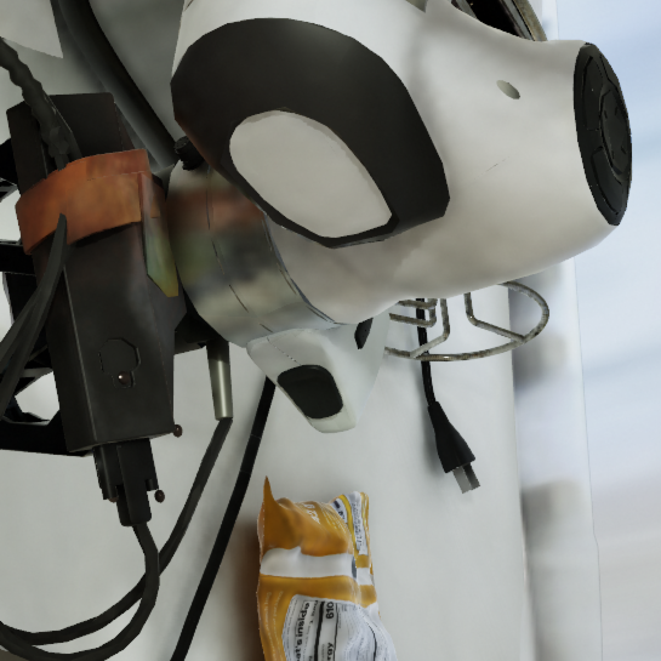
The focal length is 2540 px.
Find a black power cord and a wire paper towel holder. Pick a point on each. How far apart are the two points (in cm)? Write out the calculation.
Black power cord: pixel (450, 460), depth ≈ 164.1 cm
Wire paper towel holder: pixel (445, 334), depth ≈ 161.1 cm
Gap in the image plane ≈ 8.2 cm
Depth gap = 164.1 − 161.1 = 3.0 cm
Distance = √(gap in the image plane² + depth gap²) = √(8.2² + 3.0²) = 8.7 cm
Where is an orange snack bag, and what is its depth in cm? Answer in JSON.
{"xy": [305, 604], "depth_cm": 143.8}
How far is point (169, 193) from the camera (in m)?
0.99
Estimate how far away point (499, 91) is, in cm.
90.2
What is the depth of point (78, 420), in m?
0.94
